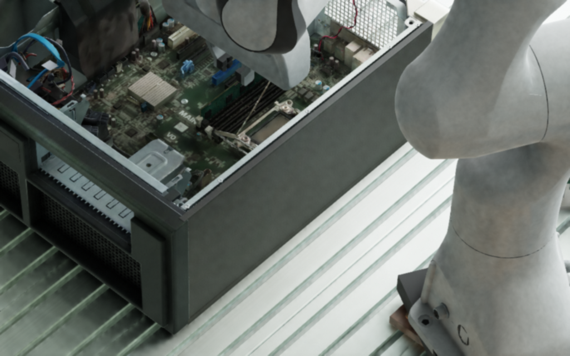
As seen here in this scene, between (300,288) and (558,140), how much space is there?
1.407 ft

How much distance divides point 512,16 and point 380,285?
49.6cm

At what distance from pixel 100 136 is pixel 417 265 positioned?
0.385m

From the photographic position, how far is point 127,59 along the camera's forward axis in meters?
2.461

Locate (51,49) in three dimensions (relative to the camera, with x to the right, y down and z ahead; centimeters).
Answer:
(-25.9, -14.2, 226.9)

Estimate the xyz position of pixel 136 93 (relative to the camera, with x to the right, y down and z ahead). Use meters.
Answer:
(-0.176, -0.100, 2.420)

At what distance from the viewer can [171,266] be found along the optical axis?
2133 mm

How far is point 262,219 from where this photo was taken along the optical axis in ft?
7.339

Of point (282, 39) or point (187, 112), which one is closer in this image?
point (282, 39)

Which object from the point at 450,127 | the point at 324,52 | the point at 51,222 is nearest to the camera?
the point at 450,127

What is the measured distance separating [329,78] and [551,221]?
47.2 centimetres

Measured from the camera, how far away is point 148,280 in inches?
85.42

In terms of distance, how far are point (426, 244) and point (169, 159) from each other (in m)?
0.309

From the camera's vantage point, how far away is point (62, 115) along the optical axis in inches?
86.62

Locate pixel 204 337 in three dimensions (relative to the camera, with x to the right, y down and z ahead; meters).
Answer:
(-0.088, 0.173, 2.223)

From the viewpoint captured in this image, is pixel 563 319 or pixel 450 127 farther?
pixel 563 319

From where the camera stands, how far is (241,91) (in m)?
2.422

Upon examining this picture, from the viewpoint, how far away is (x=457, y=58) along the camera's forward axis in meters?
1.904

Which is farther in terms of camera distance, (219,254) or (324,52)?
(324,52)

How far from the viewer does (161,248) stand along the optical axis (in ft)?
6.927

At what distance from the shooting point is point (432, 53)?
1.927 m

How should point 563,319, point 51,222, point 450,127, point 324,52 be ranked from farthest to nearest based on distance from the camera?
point 324,52
point 51,222
point 563,319
point 450,127

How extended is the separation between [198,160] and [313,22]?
0.257 metres
